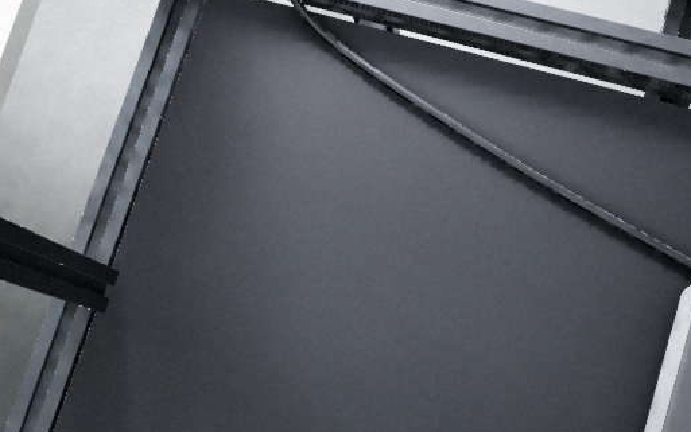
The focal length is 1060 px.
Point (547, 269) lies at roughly six hundred seventy-seven millimetres from the camera.
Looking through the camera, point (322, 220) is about seven hundred three millimetres away.
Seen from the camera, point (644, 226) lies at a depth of six hundred seventy-four millimetres.
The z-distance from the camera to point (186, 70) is seven hundred thirty-seven millimetres.
